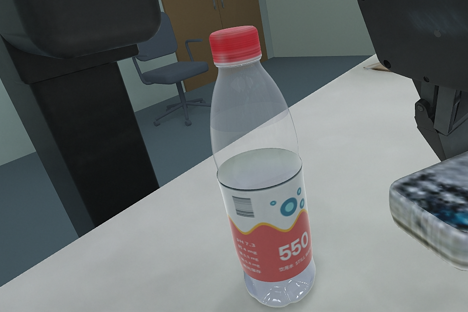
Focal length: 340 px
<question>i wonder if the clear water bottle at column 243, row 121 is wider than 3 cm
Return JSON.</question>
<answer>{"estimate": true}</answer>
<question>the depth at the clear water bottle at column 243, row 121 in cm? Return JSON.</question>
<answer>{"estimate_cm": 21.9}</answer>
